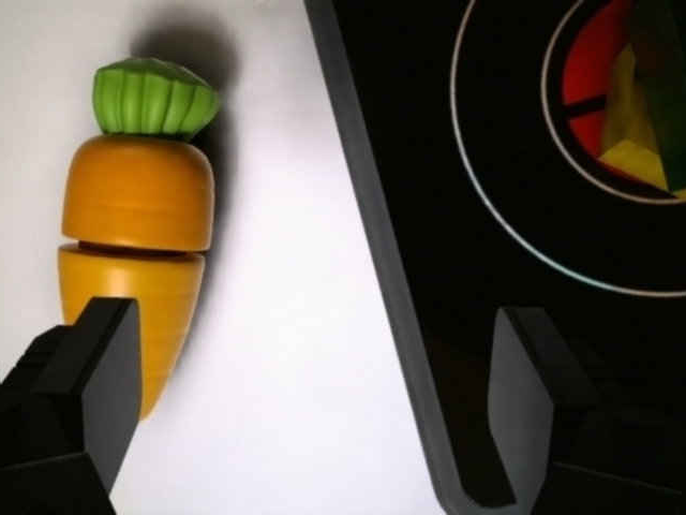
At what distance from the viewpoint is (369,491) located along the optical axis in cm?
25.4

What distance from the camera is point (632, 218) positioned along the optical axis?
0.242 metres

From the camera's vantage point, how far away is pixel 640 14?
0.620ft

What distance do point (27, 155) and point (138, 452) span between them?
89 mm

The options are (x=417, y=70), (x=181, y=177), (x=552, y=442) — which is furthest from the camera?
(x=417, y=70)

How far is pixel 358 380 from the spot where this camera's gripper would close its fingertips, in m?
0.102

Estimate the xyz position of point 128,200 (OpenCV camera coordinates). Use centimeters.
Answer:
(-5.1, -1.4, 22.4)

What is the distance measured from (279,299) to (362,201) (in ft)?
0.116

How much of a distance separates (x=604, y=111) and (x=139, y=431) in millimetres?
152

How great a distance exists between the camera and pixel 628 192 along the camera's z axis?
0.242 meters

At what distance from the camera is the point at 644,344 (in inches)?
9.52

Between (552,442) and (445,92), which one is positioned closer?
(552,442)

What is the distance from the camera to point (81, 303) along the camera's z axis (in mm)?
229

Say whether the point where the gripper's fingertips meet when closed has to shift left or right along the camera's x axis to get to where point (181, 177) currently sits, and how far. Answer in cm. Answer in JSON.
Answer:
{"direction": "left", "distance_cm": 3.5}

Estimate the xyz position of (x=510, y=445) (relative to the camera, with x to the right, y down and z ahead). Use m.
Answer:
(0.025, 0.028, 0.142)

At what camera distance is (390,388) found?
0.832 ft

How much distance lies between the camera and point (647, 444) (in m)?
0.108

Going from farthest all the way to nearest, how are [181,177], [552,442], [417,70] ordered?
1. [417,70]
2. [181,177]
3. [552,442]

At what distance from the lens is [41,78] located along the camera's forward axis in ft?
0.873

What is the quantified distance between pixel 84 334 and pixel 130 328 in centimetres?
1.2

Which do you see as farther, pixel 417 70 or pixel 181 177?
pixel 417 70

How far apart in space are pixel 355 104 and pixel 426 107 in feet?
0.062

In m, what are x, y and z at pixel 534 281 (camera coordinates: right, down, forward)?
(0.050, 0.006, 0.245)

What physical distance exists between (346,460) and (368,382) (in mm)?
22

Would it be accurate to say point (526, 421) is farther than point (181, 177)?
No

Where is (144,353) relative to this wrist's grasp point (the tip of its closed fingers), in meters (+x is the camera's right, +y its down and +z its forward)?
(-0.045, 0.007, 0.078)

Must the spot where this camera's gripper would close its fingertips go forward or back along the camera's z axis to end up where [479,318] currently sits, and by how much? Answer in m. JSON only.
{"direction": "forward", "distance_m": 0.092}
